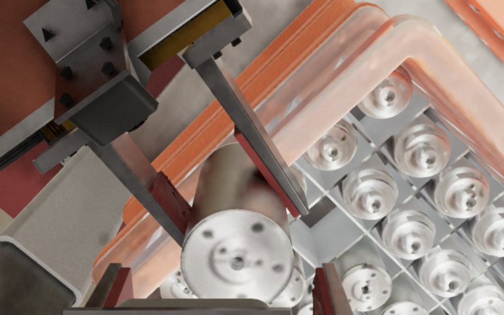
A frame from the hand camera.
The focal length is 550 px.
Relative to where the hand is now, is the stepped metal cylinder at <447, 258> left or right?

From what I can see, right.

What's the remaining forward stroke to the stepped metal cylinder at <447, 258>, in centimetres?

Looks like 20.9 centimetres.

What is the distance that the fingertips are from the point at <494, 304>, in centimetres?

Distance is 31.2 centimetres.

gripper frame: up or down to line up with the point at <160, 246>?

Go down.

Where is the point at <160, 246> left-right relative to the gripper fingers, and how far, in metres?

Maybe 0.048 metres left.

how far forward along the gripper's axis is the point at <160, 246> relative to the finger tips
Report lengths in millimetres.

About 161 millimetres along the axis.

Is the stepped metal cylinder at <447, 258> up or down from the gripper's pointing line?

You'd move down.

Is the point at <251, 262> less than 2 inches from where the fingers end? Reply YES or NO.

YES.

